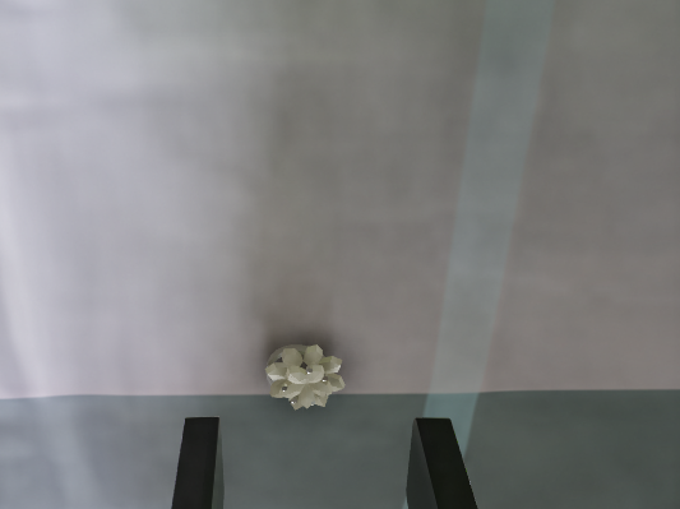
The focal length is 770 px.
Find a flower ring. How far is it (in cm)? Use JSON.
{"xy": [306, 392], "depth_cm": 19.9}
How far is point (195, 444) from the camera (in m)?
0.141
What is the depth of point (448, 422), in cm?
14.5
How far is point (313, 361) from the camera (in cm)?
19.7
